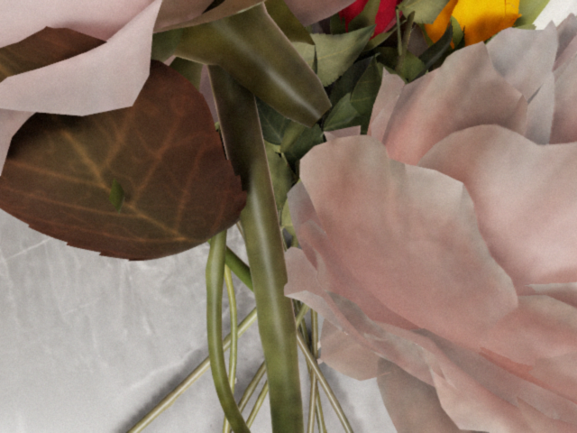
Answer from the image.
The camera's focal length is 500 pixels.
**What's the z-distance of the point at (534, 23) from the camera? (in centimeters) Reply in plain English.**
Looking through the camera, the point at (534, 23) is about 29.9 centimeters away.

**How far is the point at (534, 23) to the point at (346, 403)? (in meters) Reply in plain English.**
The actual distance between the point at (534, 23) and the point at (346, 403) is close to 0.250 meters.

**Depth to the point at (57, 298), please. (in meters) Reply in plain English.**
From where the picture was taken, the point at (57, 298) is about 0.267 meters away.

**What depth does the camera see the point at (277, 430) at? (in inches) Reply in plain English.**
The point at (277, 430) sits 3.0 inches from the camera.

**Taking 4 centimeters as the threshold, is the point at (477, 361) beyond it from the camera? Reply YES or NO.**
YES

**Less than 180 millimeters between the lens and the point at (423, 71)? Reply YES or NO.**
NO

